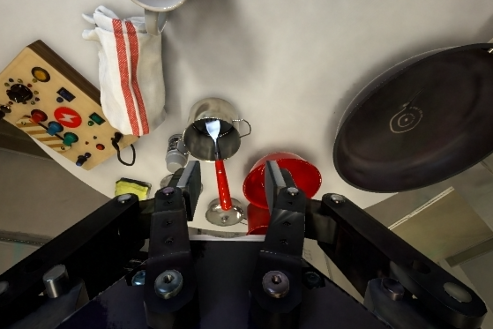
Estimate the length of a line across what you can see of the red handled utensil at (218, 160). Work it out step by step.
True size: about 15.6 cm
Edges: (212, 120), (227, 210)
Apparent size = sqrt((227 - 212)^2 + (210 - 120)^2) = 91 px
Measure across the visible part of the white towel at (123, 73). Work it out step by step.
True size: about 15.1 cm
Edges: (120, 19), (128, 134)
Apparent size = sqrt((128 - 120)^2 + (134 - 19)^2) = 115 px
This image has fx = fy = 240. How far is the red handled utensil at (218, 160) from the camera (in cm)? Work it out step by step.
Depth = focal length * true size / apparent size = 240 * 15.6 / 91 = 41.1 cm
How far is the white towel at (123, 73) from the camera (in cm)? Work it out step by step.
Depth = focal length * true size / apparent size = 240 * 15.1 / 115 = 31.5 cm
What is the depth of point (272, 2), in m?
0.322
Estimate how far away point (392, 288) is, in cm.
7.0
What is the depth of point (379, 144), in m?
0.495
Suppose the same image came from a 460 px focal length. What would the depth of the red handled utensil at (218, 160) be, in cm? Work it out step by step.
Depth = focal length * true size / apparent size = 460 * 15.6 / 91 = 78.9 cm
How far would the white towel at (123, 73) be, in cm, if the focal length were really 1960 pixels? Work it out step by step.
Depth = focal length * true size / apparent size = 1960 * 15.1 / 115 = 257.4 cm
